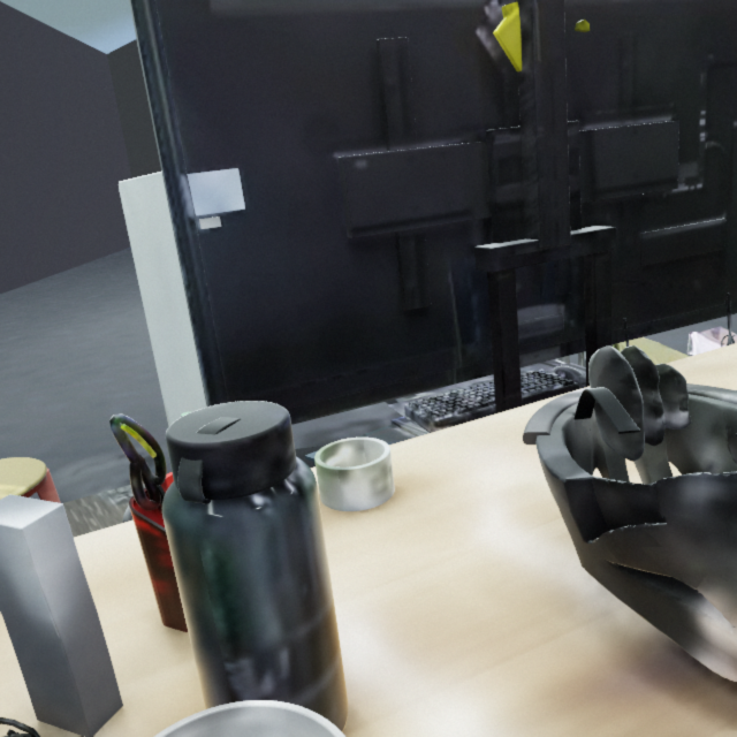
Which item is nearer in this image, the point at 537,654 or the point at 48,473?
the point at 537,654

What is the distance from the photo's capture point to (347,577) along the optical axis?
0.577 metres

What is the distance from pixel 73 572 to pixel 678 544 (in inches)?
14.33

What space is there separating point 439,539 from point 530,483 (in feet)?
0.459

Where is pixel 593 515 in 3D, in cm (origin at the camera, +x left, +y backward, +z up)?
(-15.3, -45.6, -10.0)

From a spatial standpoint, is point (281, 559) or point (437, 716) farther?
point (437, 716)

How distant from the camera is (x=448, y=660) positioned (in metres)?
0.469

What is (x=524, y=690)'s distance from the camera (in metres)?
0.435

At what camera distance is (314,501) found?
37.4cm

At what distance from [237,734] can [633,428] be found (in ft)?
0.970

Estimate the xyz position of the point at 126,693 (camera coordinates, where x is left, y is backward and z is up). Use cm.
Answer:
(17.0, -47.2, -22.9)

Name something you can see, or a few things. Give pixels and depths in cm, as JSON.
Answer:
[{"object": "dark water bottle", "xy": [253, 499], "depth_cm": 34.7}, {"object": "tall gray box", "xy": [51, 575], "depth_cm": 40.4}]

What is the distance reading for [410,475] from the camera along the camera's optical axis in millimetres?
753

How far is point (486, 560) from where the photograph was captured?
57.9cm

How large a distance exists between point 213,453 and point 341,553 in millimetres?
309

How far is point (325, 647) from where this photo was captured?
0.387m

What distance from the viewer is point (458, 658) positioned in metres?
0.470

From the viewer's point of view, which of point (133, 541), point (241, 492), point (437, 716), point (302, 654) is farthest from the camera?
point (133, 541)
